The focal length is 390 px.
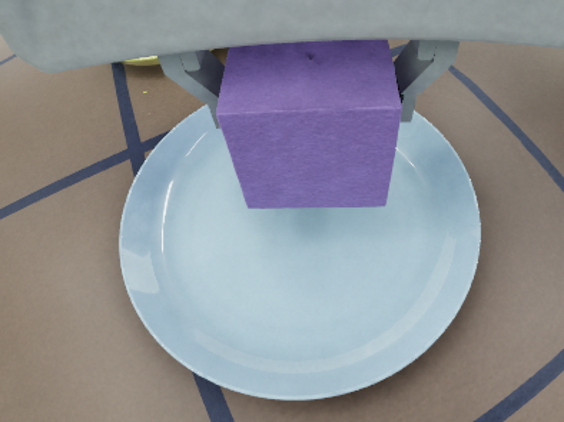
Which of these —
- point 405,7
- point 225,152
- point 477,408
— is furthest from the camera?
point 225,152

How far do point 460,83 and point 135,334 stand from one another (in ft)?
0.878

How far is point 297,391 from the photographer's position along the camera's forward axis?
0.146 metres

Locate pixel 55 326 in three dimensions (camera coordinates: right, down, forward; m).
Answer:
(-0.127, 0.068, 0.187)

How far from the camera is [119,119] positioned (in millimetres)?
265

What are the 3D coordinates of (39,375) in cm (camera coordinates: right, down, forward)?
(-13.2, 9.4, 17.3)

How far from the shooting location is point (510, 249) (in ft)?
0.613

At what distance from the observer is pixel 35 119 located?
0.917 feet

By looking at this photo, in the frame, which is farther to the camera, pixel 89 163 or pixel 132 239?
pixel 89 163

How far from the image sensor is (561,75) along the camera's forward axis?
25.1 cm

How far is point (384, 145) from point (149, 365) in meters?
0.149

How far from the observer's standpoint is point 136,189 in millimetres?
205

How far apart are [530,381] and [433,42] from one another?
162 mm

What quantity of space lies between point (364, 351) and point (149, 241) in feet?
0.403

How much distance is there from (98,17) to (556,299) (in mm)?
239

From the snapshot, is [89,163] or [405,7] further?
[89,163]

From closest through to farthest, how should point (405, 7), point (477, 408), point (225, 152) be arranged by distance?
point (405, 7) → point (477, 408) → point (225, 152)

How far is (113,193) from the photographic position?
0.230 meters

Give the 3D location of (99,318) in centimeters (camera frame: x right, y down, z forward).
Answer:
(-9.8, 6.0, 18.9)

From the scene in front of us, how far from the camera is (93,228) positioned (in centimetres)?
21.9

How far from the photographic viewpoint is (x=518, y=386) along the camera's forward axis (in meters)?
0.151

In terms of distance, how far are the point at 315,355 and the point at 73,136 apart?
0.232 meters

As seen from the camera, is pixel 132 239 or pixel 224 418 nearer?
pixel 224 418
